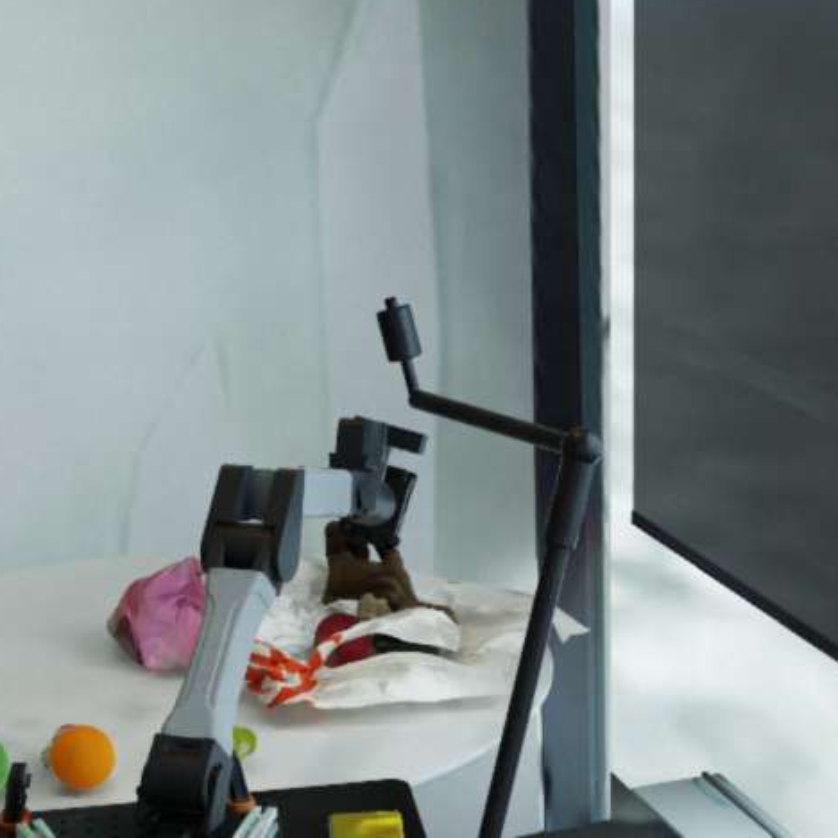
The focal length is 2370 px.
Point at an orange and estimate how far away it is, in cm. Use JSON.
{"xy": [83, 756], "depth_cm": 263.6}
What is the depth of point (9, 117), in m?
3.698
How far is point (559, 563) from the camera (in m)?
2.223
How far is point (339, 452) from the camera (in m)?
2.838
